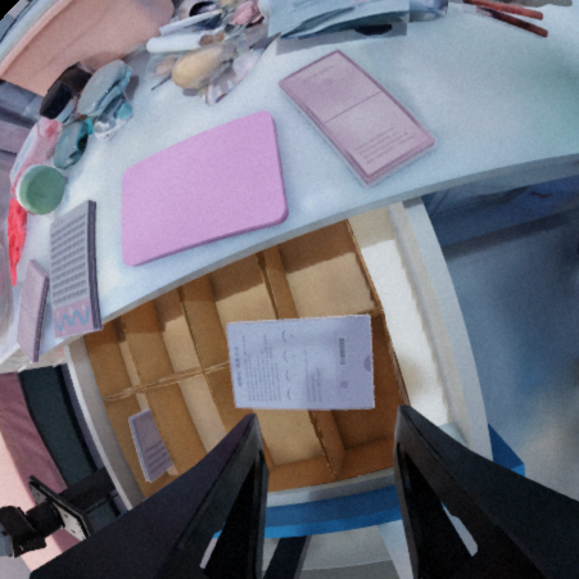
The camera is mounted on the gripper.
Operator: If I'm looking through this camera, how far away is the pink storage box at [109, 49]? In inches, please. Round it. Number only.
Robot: 12
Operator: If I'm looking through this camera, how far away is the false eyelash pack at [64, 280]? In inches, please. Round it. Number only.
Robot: 12
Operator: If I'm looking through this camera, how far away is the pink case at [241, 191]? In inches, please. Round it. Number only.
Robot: 9
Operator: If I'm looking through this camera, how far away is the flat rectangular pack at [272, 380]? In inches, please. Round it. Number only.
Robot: 12
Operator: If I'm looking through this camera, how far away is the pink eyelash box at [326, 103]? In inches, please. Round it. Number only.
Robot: 9
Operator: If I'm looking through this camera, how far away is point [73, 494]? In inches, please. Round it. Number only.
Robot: 16
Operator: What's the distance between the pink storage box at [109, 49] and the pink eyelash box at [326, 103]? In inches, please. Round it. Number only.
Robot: 14
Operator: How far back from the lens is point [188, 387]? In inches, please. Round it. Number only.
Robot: 17
